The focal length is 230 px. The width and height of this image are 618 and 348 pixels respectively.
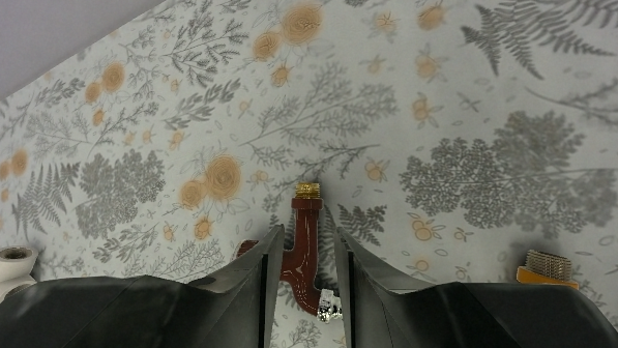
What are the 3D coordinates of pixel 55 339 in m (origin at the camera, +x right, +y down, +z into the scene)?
(-0.030, 0.019, 0.028)

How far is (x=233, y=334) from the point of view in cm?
6.7

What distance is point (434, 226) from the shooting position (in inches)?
6.91

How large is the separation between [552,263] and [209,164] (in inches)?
11.23

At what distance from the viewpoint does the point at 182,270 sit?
24.6 cm

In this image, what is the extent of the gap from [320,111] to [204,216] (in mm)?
161

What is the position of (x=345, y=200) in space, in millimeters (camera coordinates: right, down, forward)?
(32, 23, 200)

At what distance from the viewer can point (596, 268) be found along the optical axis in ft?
0.469

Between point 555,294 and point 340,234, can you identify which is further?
point 340,234

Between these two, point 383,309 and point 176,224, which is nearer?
point 383,309

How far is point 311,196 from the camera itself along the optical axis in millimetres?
187

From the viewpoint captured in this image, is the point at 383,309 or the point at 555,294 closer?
the point at 555,294

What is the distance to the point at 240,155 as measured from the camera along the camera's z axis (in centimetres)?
23.8

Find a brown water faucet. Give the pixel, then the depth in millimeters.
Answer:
(305, 266), 181 millimeters

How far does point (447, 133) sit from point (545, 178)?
7.0cm

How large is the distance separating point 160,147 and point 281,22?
19.3 centimetres

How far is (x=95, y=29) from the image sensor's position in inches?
12.26

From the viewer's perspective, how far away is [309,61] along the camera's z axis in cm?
22.3
